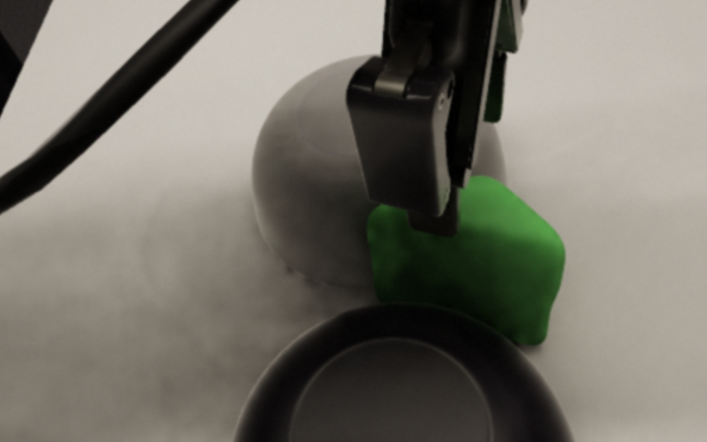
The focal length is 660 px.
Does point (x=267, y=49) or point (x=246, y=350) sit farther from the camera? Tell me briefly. Point (x=267, y=49) sits farther back.
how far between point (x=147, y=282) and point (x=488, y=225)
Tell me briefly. approx 226 mm
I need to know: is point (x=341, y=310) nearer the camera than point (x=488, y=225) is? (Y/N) N
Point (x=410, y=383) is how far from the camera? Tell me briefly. It's about 277 mm away.
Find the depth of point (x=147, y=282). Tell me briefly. About 417 mm.
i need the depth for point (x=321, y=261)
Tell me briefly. That's 381 mm.
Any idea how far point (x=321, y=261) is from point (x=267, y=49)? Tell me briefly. Close to 245 mm.
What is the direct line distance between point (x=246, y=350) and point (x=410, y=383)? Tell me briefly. approx 131 mm
